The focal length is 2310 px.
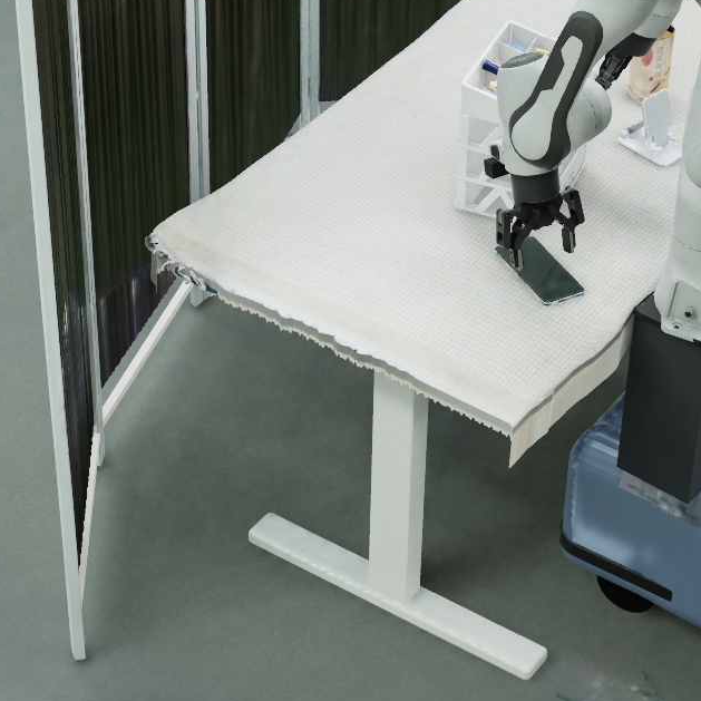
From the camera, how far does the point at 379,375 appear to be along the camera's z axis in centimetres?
378.2

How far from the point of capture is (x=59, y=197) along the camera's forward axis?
3.680 m

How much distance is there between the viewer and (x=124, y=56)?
13.355ft

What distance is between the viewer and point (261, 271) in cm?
365.9

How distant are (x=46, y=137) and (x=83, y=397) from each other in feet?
2.356

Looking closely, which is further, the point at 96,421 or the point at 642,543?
the point at 96,421

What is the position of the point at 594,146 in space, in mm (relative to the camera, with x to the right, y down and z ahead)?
(417, -348, 3944)

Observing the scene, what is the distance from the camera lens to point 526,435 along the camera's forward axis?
3.441 meters

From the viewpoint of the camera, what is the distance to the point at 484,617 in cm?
404.8

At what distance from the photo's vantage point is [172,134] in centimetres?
439.9

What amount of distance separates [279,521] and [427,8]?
50.96 inches

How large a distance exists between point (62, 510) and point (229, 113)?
3.821 ft

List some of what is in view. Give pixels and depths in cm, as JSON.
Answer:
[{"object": "white phone stand", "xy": [654, 124], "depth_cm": 389.0}]

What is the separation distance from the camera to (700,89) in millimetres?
3313

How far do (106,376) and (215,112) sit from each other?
60.1 cm

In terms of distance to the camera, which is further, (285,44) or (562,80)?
(285,44)

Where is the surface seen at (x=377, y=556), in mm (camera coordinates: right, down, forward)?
(47, 361, 4040)

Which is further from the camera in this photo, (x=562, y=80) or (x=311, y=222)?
(x=311, y=222)
